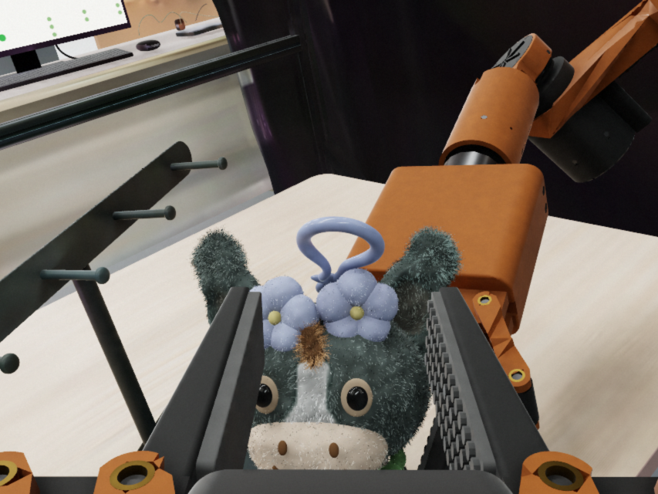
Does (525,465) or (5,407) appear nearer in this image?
(525,465)

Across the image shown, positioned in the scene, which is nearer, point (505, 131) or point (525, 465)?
point (525, 465)

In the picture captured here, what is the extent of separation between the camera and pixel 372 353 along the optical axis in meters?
0.215

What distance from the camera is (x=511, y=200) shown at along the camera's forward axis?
0.314 metres

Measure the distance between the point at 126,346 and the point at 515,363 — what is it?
46.2 cm

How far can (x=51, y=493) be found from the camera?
9.5 centimetres

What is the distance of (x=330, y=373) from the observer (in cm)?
21.2

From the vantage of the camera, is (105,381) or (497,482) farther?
(105,381)

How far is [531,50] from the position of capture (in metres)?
0.421

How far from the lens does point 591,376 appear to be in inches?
18.36

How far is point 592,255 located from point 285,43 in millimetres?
1219

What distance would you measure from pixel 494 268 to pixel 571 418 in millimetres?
203

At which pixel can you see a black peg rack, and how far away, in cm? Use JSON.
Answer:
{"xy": [29, 281], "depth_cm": 33.6}

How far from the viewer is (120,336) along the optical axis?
0.647 metres

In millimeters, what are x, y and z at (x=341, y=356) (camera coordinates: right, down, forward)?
(4, 35, 213)

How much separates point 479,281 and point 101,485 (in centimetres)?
21.9

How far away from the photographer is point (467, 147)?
367mm

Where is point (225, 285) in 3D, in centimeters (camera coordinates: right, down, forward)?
(-3.7, 1.4, 23.6)
